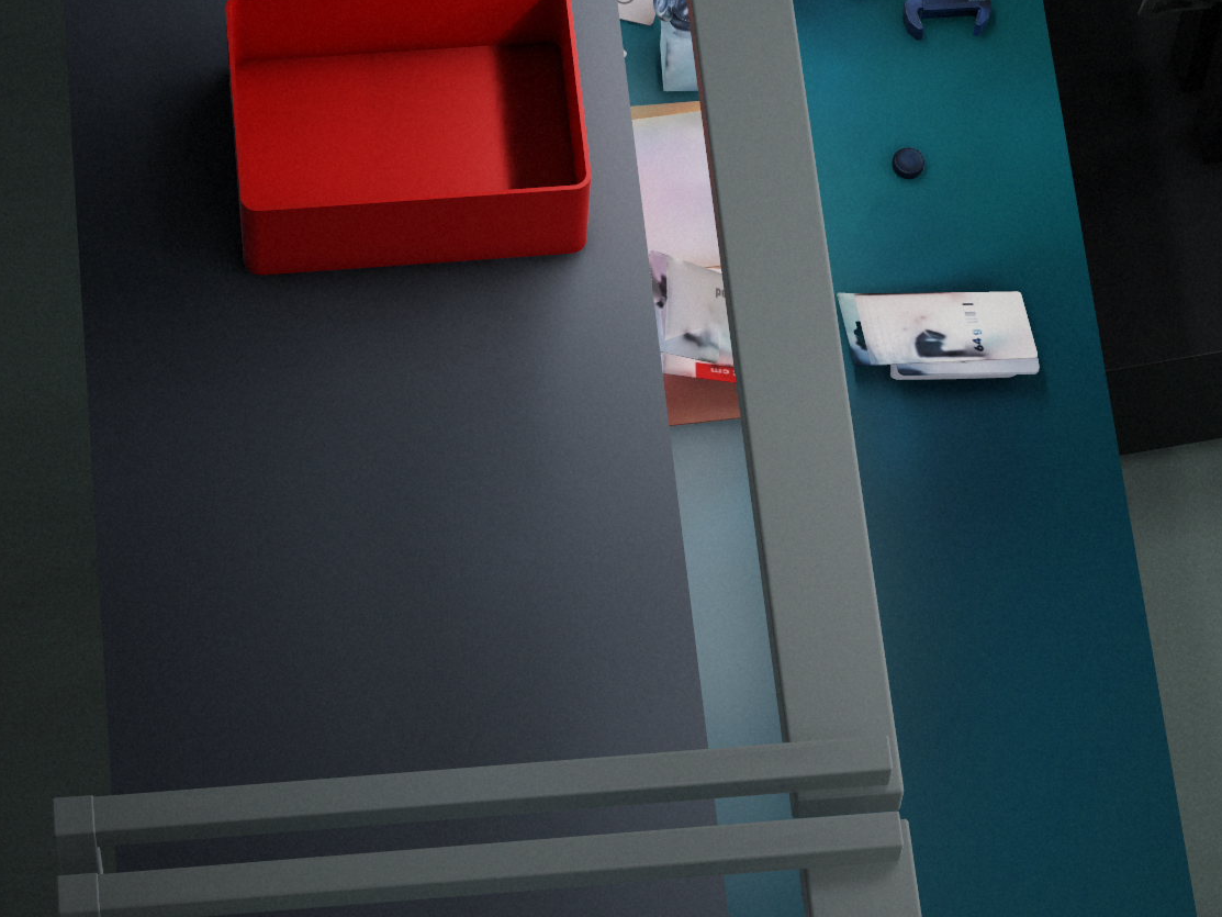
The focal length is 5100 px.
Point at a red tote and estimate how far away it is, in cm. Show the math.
Position in the image: (489, 134)
Edge pixels: (233, 135), (583, 110)
Apparent size = sqrt((583 - 233)^2 + (135 - 110)^2) = 351 px
Real size: about 31.1 cm
Depth = focal length * real size / apparent size = 5100 * 31.1 / 351 = 451.9 cm
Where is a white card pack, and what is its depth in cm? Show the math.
Position in the image: (888, 322)
Edge pixels: (847, 337), (1032, 334)
Apparent size = sqrt((1032 - 847)^2 + (337 - 334)^2) = 185 px
Real size: about 17.6 cm
Depth = focal length * real size / apparent size = 5100 * 17.6 / 185 = 485.2 cm
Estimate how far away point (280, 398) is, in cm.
437.1
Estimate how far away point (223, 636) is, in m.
4.262
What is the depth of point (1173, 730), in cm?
554.3
